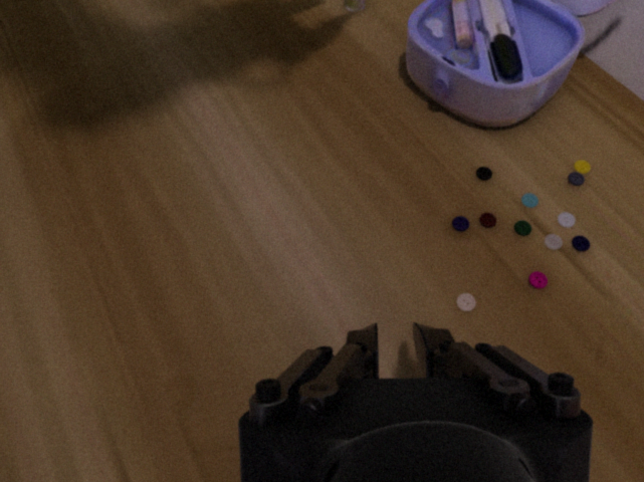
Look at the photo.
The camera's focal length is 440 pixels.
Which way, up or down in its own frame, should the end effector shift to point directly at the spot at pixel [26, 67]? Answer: For pointing at the spot at pixel [26, 67], the required vertical shift in the gripper's own frame is up.
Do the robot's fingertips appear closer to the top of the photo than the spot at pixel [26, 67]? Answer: No.
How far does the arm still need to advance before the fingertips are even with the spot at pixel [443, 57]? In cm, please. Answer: About 10.1 cm.
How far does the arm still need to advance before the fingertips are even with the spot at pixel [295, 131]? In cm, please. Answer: About 11.7 cm.
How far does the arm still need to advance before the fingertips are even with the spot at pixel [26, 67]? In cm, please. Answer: About 15.8 cm.
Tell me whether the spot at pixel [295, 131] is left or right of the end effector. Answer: That's left.
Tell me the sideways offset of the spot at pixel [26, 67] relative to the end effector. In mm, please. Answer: Close to 292 mm to the left.
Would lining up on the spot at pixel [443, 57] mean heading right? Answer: Yes
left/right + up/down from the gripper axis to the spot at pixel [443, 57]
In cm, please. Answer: Move 3.9 cm to the right and 16.6 cm up.
